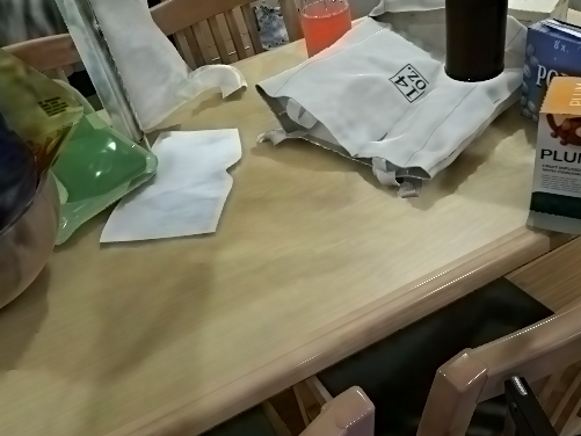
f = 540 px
Q1. What is the Euclidean distance between the white paper sheet at [207, 158] and the tea carton at [571, 149]?
A1. Roughly 521mm.

Q2. Any idea how far the surface at [370, 85] is from the surface at [560, 26]?
A2. Roughly 264mm.

Q3. Estimate how far from the lens the surface at [379, 158] is.
A3. Roughly 712mm.

Q4. Compare the surface at [370, 85] with the surface at [421, 224]: which one is closer to the camera?
A4. The surface at [421, 224].

Q5. Give the 3D distance separating the surface at [307, 299] and the surface at [379, 158].
A5. Roughly 231mm.

Q6. distance camera the white paper sheet at [207, 158]
A6. Roughly 850mm.

